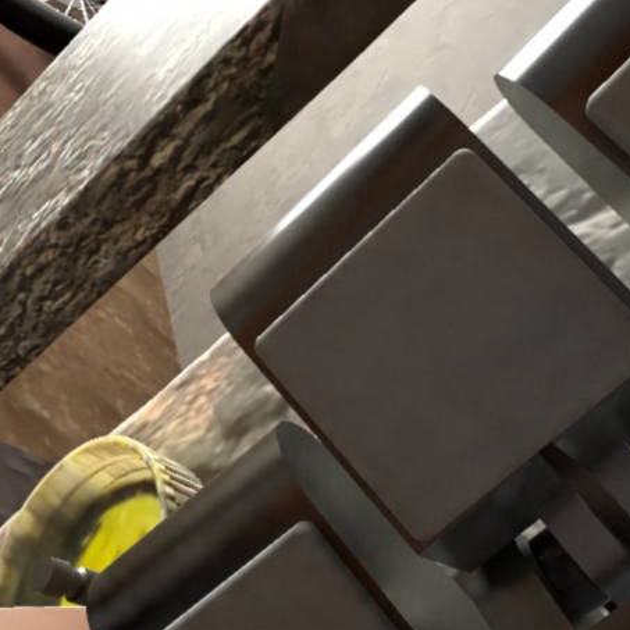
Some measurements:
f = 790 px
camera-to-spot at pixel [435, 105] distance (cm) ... 7.1
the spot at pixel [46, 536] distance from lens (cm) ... 24.5
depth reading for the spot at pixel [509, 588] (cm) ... 7.7
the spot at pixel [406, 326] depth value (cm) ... 6.9
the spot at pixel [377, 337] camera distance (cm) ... 6.9
